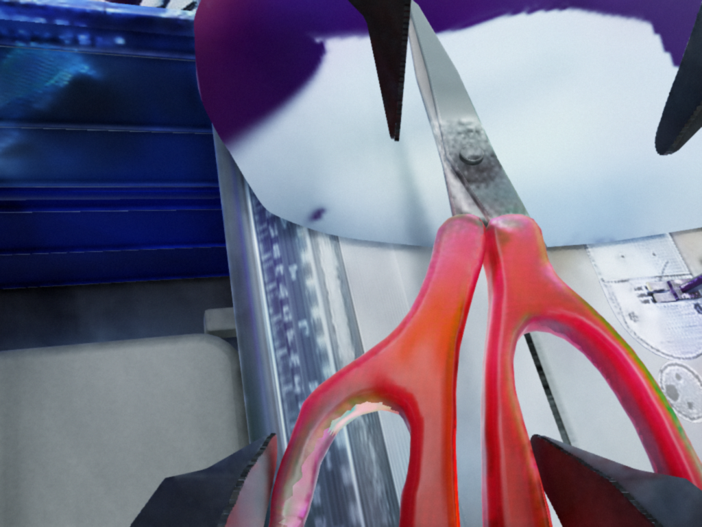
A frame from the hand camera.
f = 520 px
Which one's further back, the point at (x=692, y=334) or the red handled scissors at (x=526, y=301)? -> the point at (x=692, y=334)
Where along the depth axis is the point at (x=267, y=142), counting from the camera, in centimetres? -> 23.8 cm or so.
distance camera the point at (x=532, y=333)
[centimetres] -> About 23.2 cm from the camera.
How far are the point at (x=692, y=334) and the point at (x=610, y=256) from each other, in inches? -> Looks like 2.1 in.
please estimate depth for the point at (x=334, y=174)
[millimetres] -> Close to 240 mm.
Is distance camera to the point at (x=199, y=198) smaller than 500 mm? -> no
